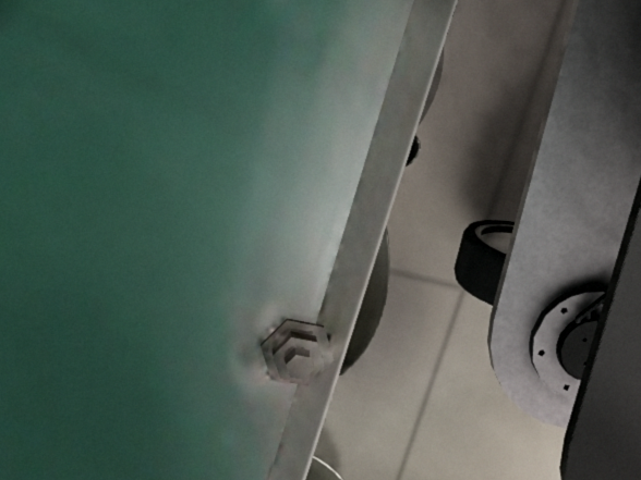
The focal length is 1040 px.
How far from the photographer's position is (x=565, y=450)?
2.004 feet

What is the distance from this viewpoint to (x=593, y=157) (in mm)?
729

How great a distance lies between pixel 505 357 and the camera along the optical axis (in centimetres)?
77.7

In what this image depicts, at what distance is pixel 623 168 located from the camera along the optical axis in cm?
73.4

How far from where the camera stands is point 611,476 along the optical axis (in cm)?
61.4

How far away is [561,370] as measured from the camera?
0.776m

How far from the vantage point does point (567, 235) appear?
2.455 ft

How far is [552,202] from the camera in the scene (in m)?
0.738

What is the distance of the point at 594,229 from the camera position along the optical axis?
2.456 feet
